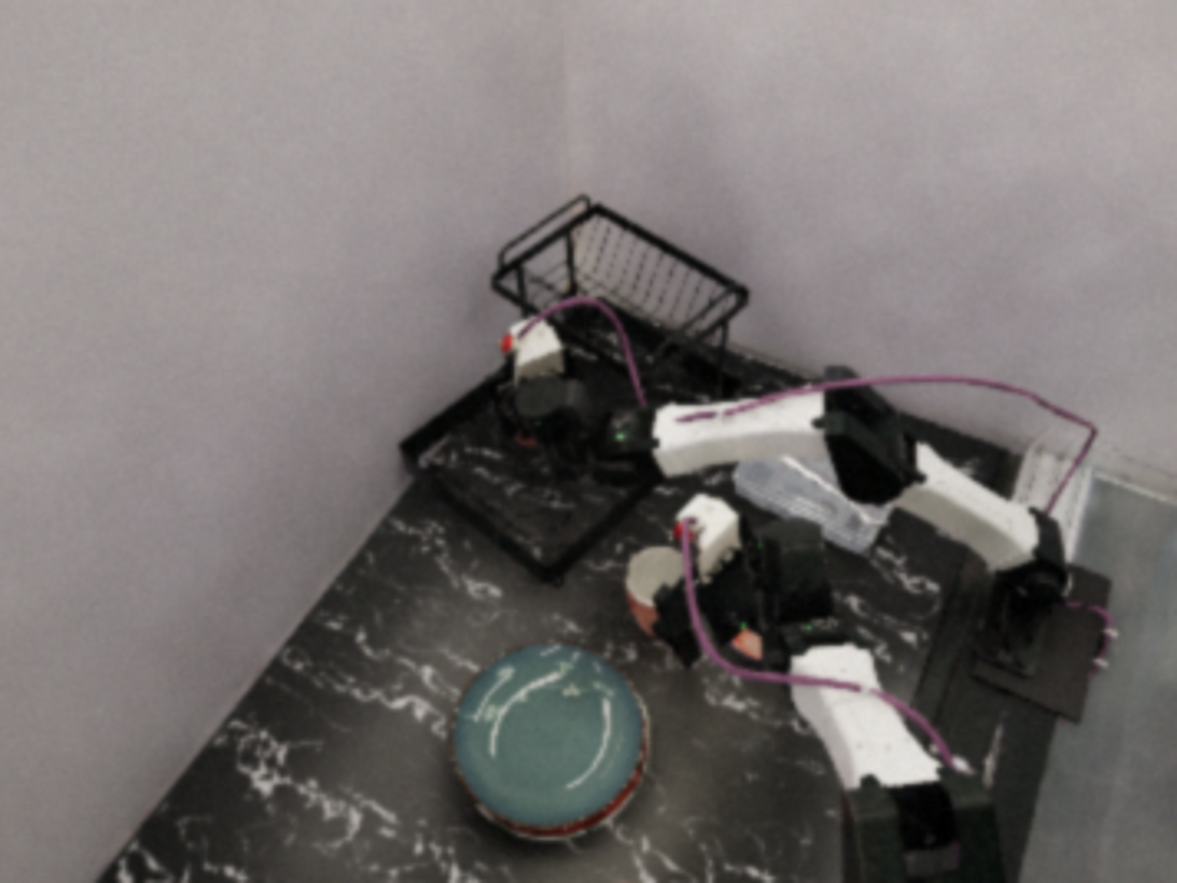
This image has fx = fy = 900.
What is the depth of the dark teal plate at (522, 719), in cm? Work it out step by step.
True size ≈ 21.3 cm
Edge pixels: (458, 779), (636, 691)
Size in the image = √((636 − 458)² + (779 − 691)²) = 199 px
Distance = focal length × true size / size in the image = 900 × 21.3 / 199 = 96.3 cm
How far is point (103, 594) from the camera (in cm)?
81.7
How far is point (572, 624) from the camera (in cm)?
112.2
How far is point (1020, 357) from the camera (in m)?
1.168
